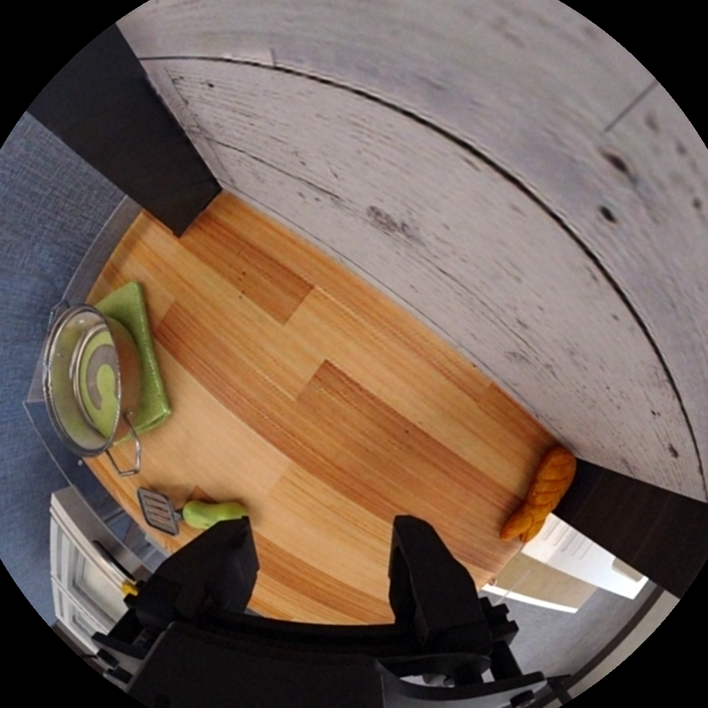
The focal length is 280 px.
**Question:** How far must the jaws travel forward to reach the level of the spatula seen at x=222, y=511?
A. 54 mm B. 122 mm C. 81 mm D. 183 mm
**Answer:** A. 54 mm

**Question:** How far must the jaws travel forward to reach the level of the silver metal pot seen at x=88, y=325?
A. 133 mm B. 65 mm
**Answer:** B. 65 mm

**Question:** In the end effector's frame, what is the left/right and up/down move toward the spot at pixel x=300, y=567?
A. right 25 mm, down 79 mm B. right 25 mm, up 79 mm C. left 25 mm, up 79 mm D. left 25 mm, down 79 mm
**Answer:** D. left 25 mm, down 79 mm

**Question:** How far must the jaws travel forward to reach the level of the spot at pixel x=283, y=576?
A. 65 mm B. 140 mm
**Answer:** A. 65 mm

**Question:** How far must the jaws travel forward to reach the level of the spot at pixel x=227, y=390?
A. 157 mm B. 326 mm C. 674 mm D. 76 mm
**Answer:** D. 76 mm

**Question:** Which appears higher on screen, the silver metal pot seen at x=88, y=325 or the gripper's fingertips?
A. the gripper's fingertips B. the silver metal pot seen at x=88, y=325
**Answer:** B. the silver metal pot seen at x=88, y=325

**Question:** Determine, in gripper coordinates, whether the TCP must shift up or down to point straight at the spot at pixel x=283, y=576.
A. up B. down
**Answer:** B. down

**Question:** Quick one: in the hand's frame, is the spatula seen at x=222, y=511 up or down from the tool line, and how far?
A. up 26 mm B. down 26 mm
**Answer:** B. down 26 mm

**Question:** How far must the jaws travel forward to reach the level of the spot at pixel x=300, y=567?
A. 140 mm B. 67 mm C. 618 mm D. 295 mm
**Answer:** B. 67 mm

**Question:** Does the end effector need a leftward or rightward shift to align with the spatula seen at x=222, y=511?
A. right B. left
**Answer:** B. left

